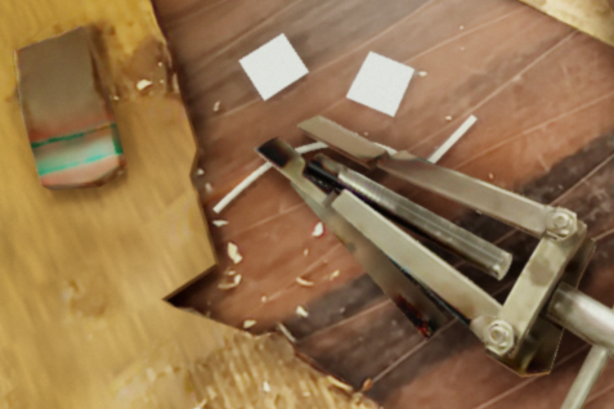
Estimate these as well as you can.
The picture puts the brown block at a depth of 302 mm.
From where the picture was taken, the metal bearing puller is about 259 mm away.
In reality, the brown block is 32 mm wide.
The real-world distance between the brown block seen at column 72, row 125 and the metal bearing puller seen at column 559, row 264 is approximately 183 mm.
